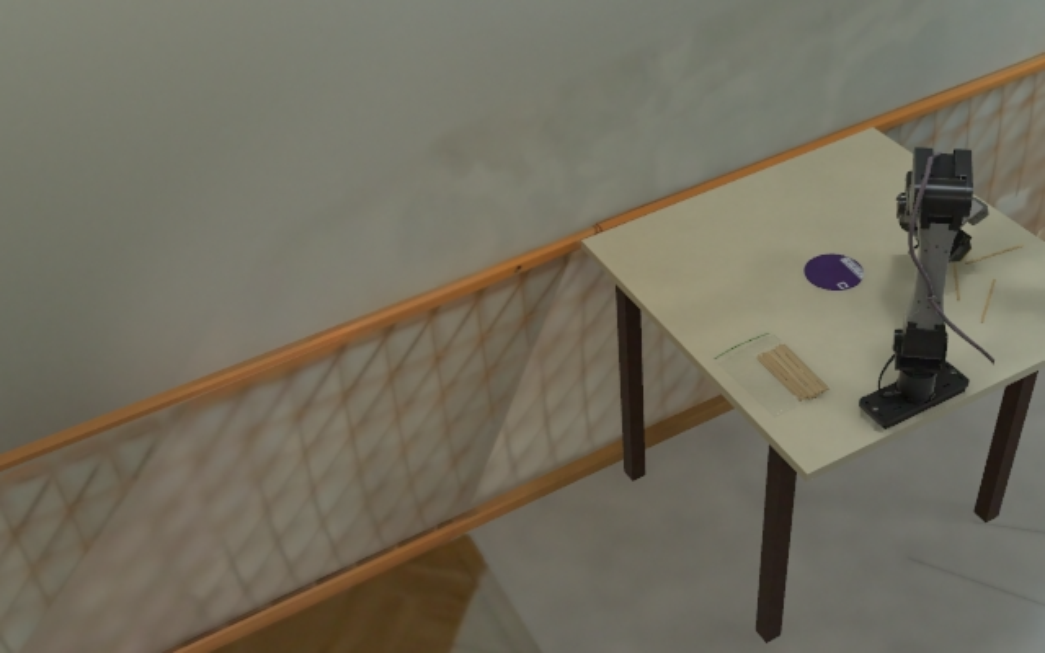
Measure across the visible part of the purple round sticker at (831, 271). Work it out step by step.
True span ≈ 12.1 cm
Opposite edges: (803, 271), (863, 271)
Span in pixels = 863 - 803 = 60 px
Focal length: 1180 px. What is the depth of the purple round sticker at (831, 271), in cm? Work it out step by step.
Depth = focal length · true span / span in pixels = 1180 · 12.1 / 60 = 238.0 cm
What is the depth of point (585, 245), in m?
2.555
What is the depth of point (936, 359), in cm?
205.9
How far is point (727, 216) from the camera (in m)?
2.585
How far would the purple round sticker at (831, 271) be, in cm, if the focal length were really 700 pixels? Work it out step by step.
Depth = focal length · true span / span in pixels = 700 · 12.1 / 60 = 141.2 cm
